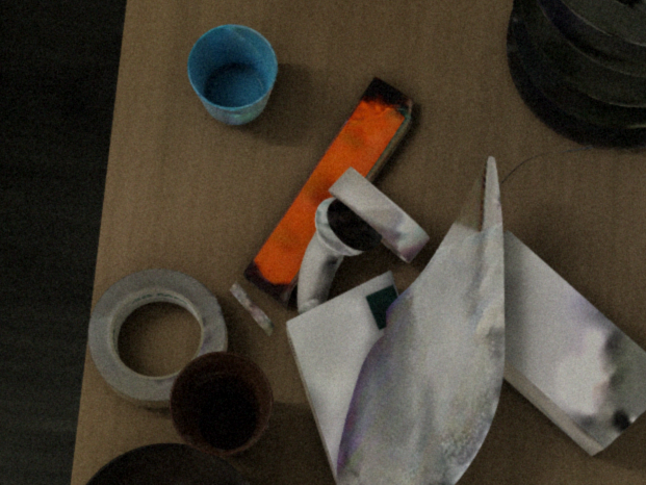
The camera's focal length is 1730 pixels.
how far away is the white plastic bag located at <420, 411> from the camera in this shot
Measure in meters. Roughly 1.43 metres
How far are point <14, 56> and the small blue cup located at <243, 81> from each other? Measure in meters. Roughly 0.84 metres
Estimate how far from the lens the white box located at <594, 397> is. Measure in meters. Roughly 1.45 metres
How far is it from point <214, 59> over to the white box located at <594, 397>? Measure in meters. Roughly 0.45 metres
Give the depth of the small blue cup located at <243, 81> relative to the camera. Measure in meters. Roughly 1.58 metres
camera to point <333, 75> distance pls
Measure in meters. Roughly 1.58 metres
